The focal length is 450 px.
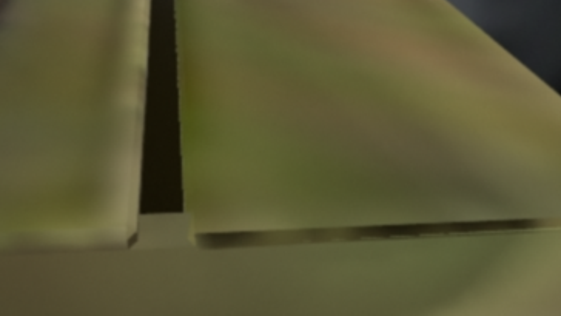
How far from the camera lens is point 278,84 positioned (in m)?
0.044

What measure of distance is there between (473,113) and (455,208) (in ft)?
0.044

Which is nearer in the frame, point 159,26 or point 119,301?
point 119,301

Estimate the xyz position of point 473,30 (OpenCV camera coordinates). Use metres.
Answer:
(0.023, -0.016, 0.058)

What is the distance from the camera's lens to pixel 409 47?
0.174 feet

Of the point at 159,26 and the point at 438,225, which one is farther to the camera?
the point at 159,26

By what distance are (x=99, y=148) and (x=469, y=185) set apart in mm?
28

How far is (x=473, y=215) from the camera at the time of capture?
35 mm

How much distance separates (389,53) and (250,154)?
2.4 cm

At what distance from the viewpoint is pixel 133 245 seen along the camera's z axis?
0.029 meters

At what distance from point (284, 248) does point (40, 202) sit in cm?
1.7

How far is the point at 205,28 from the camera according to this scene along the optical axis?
51mm

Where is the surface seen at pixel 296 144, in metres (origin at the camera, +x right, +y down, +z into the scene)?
(0.001, -0.001, 0.038)

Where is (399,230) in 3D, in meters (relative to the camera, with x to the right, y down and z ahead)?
(0.008, 0.005, 0.033)

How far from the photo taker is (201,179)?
34mm

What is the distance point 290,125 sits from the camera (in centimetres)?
4.0

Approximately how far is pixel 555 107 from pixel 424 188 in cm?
2.0

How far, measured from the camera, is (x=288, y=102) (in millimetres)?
42

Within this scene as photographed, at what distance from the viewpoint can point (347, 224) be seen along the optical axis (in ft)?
0.107

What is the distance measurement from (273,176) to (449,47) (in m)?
0.031
